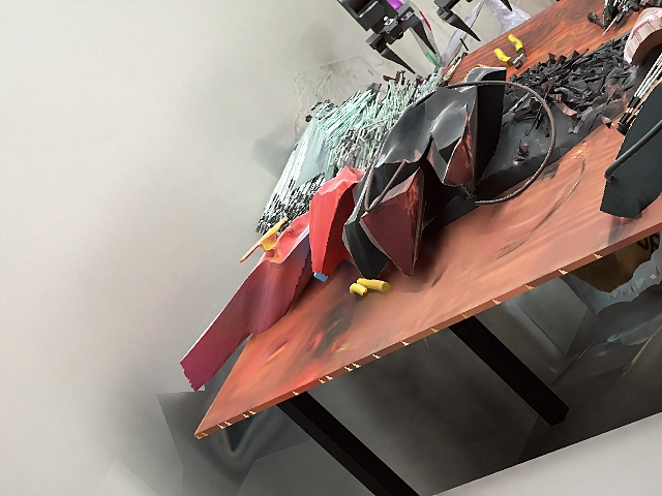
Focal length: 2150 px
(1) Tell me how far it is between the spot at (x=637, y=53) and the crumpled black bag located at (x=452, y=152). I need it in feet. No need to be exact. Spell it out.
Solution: one foot
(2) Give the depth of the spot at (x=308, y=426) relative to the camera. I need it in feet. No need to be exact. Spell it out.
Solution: twelve feet
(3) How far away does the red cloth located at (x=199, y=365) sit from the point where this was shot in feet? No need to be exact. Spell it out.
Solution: thirteen feet
